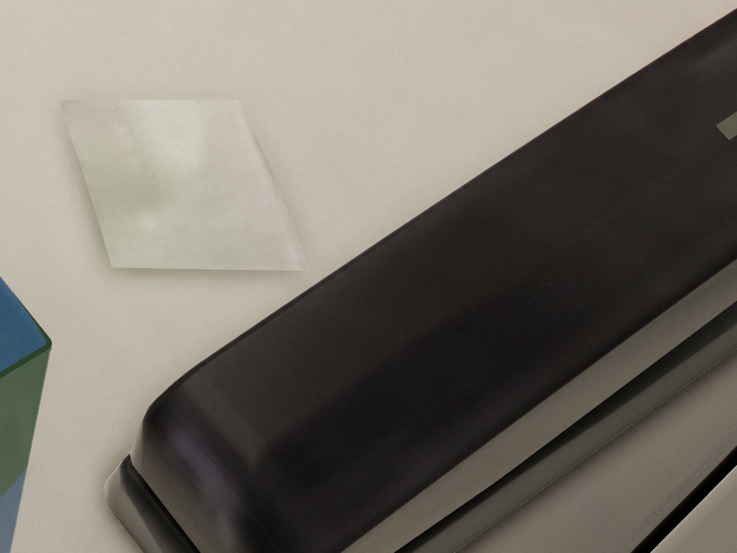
Prompt: 80 cm: is point (84, 318) farther than that from the camera?
Response: no

Prompt: 58 cm: is the small translucent square at (199, 187) farther than that from the camera?
Response: no

Prompt: 80 cm: is point (355, 33) farther than that from the camera?
Response: no

Prompt: 20 cm: is point (213, 372) farther than that from the camera?
Response: yes

Prompt: 20 cm: is point (41, 255) farther than that from the camera?
Response: yes

Prompt: 20 cm: is point (665, 204) farther than that from the camera?
Response: yes

Prompt: From the viewpoint of this shot, is point (130, 167) under 24 cm away?
Response: no

